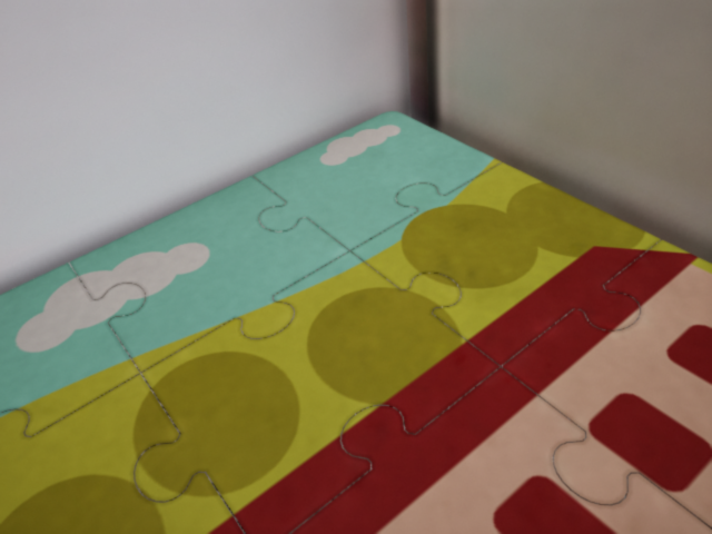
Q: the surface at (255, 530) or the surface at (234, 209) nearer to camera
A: the surface at (255, 530)
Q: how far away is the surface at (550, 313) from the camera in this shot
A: about 12 cm
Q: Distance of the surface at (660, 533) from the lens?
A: about 9 cm
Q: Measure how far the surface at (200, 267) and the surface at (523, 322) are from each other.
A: about 7 cm
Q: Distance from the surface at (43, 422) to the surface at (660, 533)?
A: about 10 cm
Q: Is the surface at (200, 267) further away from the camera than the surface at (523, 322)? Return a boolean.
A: true
